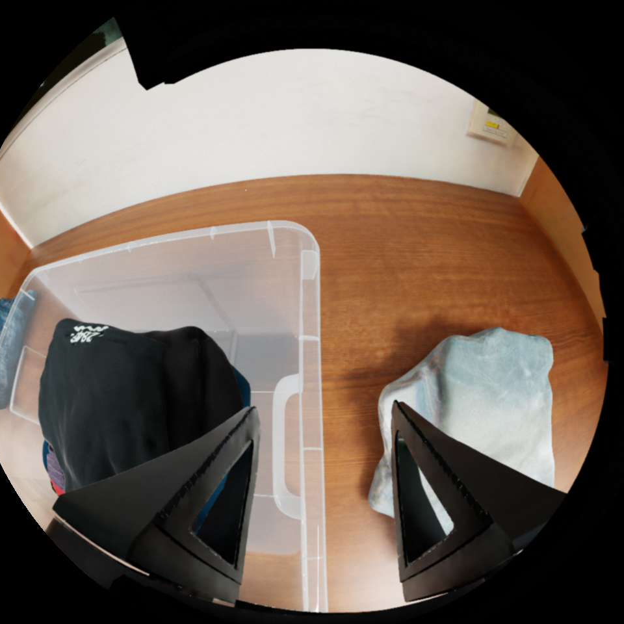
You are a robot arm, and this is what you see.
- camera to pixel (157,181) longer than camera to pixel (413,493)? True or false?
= true
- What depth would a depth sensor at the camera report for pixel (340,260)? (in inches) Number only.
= 12.5
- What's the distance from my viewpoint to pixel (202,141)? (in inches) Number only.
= 14.0
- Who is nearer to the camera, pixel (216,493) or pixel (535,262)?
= pixel (216,493)
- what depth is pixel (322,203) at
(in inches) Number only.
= 15.3
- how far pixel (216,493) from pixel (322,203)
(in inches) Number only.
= 16.6
